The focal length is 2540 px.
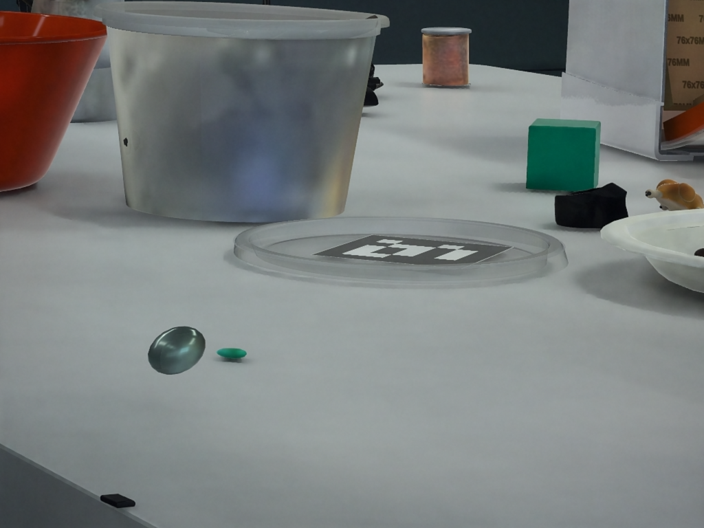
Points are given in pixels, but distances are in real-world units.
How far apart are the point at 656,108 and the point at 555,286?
0.379 metres

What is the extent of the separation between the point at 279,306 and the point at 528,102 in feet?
2.361

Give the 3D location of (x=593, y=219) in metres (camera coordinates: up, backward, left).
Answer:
(0.017, -0.982, -0.093)

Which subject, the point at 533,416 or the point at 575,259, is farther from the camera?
the point at 575,259

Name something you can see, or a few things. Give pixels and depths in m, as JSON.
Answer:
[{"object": "round container", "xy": [221, 99], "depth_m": 0.946}, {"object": "clear lid", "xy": [373, 243], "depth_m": 0.915}, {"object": "green block", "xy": [550, 168], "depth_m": 1.092}]

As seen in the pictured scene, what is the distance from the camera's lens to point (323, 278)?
85.1 centimetres

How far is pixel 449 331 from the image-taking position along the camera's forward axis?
76.2 centimetres

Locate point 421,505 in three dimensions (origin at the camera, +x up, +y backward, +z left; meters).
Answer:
(-0.053, -0.556, -0.015)

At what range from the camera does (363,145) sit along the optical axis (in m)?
1.247

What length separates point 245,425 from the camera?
2.062ft

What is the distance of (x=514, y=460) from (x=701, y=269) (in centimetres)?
23.8

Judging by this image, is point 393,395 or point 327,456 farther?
point 393,395

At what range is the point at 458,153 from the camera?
122.5 centimetres

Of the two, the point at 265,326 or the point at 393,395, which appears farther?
the point at 265,326

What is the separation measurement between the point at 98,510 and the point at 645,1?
2.358 ft

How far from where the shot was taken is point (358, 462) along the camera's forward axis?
59.4 centimetres

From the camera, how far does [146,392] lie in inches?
26.07

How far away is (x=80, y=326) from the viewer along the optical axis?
0.750 metres
